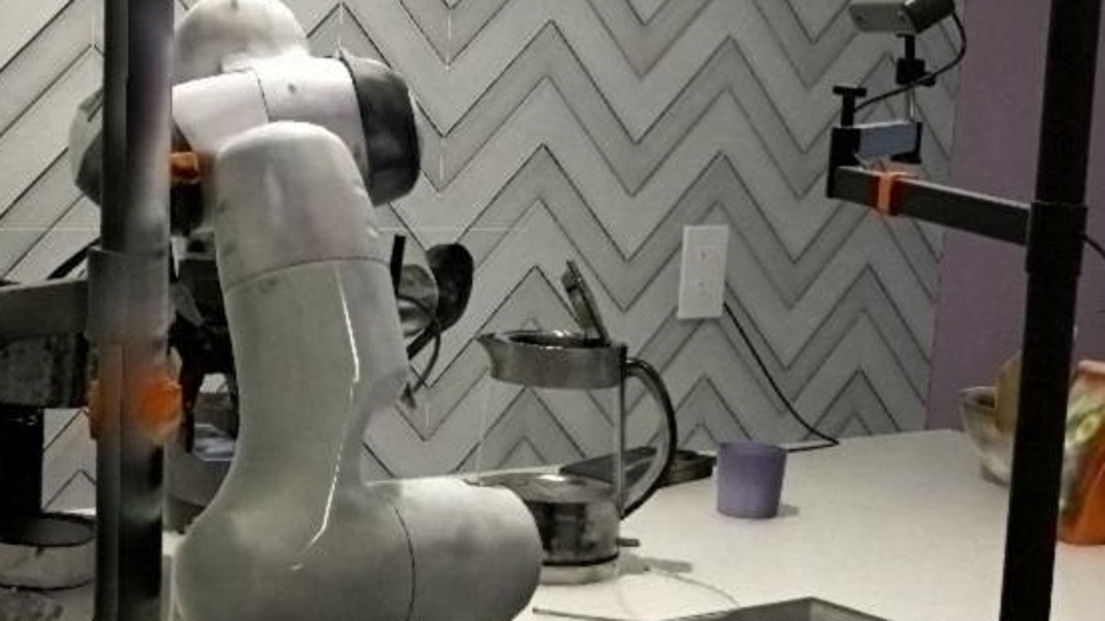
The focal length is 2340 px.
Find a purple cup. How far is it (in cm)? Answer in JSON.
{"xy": [747, 485], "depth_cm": 270.5}
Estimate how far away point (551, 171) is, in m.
2.851
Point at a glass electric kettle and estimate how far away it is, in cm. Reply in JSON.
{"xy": [533, 393], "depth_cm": 229.6}
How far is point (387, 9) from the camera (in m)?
2.639
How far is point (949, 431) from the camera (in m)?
3.453
